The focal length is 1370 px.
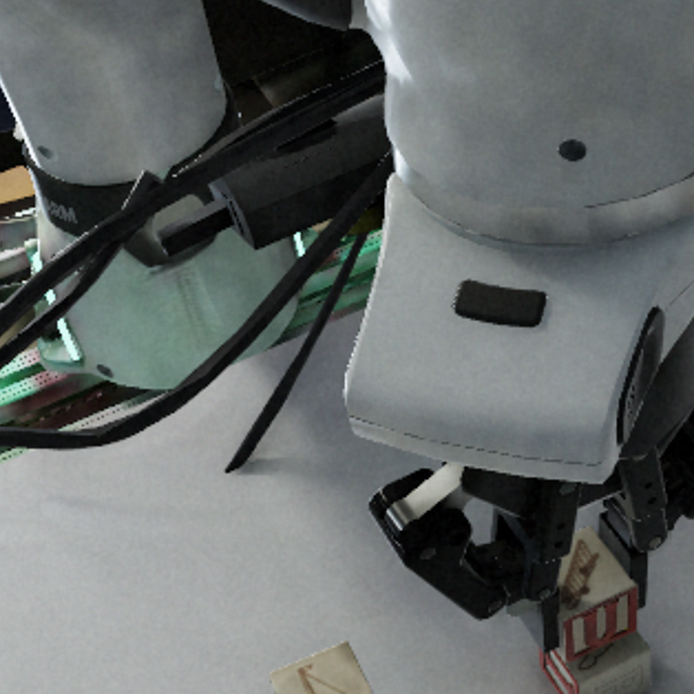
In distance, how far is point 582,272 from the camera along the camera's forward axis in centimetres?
31.9

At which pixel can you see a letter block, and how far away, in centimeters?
[597,577], 48.7 centimeters

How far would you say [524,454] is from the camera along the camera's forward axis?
30.9 cm

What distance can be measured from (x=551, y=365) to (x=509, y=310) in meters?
0.017

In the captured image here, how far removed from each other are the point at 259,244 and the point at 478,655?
22.0 centimetres

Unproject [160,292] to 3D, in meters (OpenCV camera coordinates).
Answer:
(-0.103, -0.030, 0.749)

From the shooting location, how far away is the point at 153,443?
2.147ft

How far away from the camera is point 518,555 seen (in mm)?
465

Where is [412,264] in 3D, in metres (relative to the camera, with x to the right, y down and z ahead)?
(0.015, -0.020, 0.332)

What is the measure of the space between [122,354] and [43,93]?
0.176 m

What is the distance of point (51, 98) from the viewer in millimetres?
663

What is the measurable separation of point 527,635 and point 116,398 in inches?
14.94

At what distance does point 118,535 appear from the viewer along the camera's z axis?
2.024 feet

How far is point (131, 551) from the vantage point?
609mm

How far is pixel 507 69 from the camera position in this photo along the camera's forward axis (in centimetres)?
29.3
